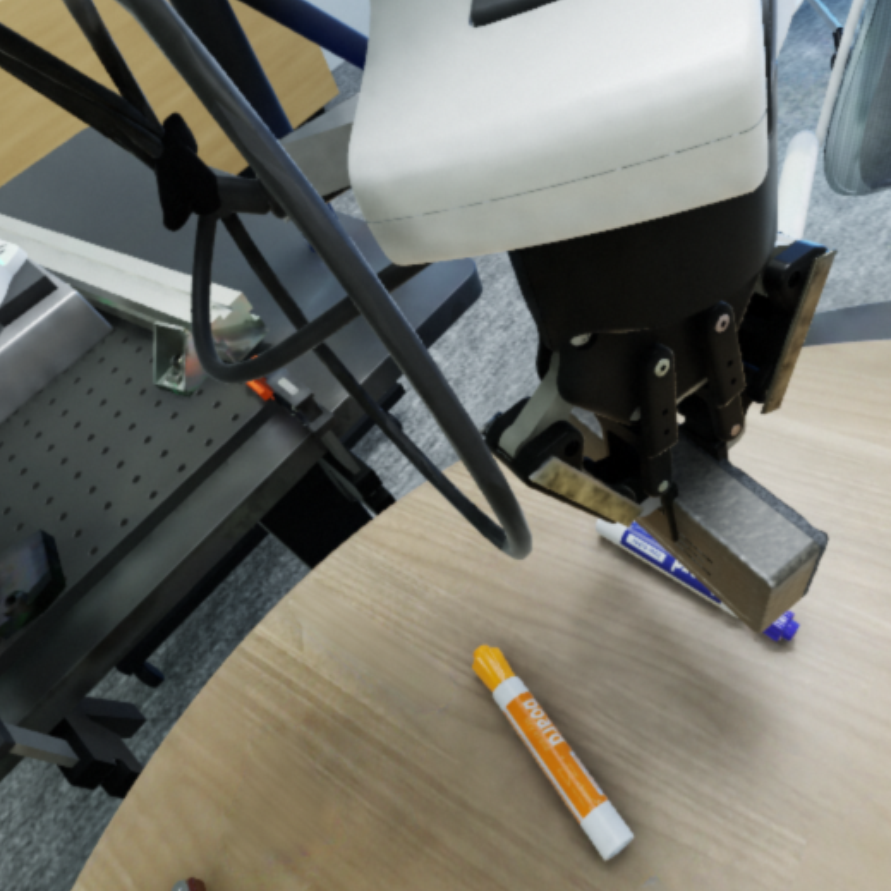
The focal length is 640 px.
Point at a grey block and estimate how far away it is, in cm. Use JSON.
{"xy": [768, 558], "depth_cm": 23.1}
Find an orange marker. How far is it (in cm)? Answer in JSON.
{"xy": [610, 838], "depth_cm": 29.3}
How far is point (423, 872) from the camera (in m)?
0.32
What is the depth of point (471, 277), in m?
0.52
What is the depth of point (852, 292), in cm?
136.9
